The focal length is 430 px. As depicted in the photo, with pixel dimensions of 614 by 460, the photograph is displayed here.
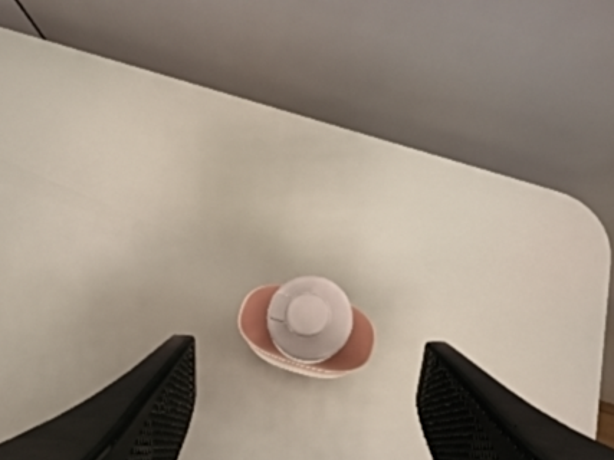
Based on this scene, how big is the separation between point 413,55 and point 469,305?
5.38 inches

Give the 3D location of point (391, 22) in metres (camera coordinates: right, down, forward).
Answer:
(0.040, -0.096, 0.203)

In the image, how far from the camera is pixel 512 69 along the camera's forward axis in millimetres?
205

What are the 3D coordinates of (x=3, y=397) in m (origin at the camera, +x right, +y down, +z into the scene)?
(-0.150, 0.084, 0.212)

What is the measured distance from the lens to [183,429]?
10.6 centimetres

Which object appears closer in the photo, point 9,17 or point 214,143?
point 214,143

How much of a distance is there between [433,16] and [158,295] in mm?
193

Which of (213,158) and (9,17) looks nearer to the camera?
(213,158)

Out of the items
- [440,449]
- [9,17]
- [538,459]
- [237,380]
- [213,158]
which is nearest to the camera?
[538,459]

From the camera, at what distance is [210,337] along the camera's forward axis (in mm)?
225

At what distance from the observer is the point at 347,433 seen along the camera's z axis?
0.210 metres

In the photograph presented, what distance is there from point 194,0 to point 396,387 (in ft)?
0.747

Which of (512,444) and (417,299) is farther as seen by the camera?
(417,299)

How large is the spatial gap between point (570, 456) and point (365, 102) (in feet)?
0.740

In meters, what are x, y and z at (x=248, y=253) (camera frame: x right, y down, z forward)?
(-0.033, 0.015, 0.242)

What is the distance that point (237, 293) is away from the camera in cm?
23.3

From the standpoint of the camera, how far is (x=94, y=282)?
233 millimetres

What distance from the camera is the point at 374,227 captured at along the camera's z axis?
25.0 centimetres

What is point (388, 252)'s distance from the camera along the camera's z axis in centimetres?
24.5

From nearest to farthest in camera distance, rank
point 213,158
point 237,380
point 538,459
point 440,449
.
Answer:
point 538,459, point 440,449, point 237,380, point 213,158

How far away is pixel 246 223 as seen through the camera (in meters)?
0.248

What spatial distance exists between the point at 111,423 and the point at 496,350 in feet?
0.691

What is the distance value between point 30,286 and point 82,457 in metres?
0.207
